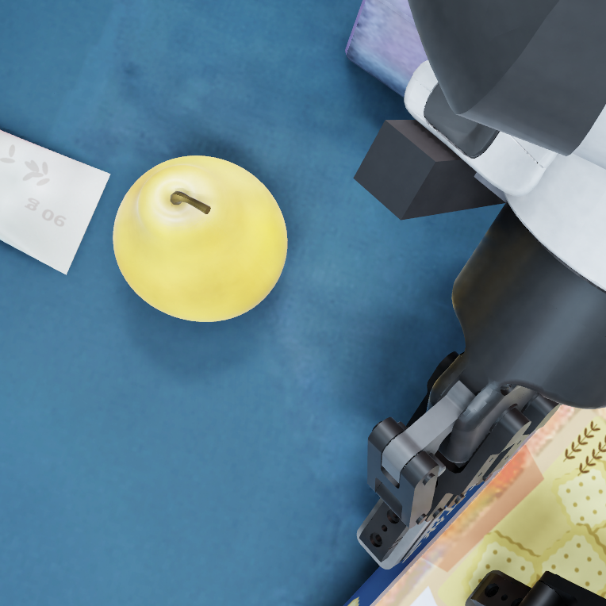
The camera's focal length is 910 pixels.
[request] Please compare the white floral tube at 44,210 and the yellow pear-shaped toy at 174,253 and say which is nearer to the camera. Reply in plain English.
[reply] Between the white floral tube at 44,210 and the yellow pear-shaped toy at 174,253, the one closer to the camera is the yellow pear-shaped toy.
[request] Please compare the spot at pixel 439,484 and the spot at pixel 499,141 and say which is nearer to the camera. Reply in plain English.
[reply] Between the spot at pixel 439,484 and the spot at pixel 499,141, the one closer to the camera is the spot at pixel 499,141.
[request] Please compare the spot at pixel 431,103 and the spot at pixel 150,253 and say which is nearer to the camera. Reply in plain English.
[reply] Between the spot at pixel 431,103 and the spot at pixel 150,253, the one closer to the camera is the spot at pixel 431,103.
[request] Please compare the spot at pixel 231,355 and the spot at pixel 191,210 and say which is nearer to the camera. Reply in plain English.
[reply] Between the spot at pixel 231,355 and the spot at pixel 191,210, the one closer to the camera is the spot at pixel 191,210.
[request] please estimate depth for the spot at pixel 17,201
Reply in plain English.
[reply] The estimated depth of the spot at pixel 17,201 from the camera is 439 millimetres.
